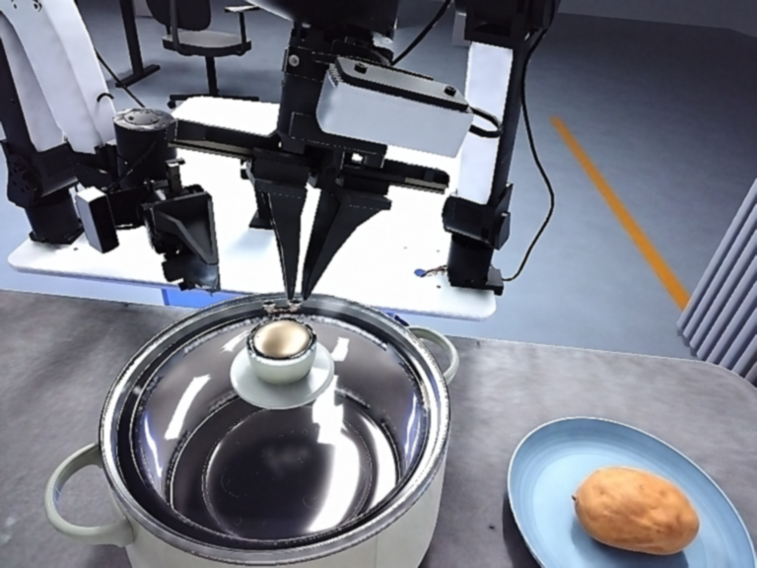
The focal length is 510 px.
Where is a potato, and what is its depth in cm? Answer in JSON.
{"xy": [604, 513], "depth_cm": 40.8}
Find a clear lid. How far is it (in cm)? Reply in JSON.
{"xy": [242, 445], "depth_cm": 30.2}
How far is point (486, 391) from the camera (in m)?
0.569
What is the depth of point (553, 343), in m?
1.819
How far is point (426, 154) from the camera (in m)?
1.080
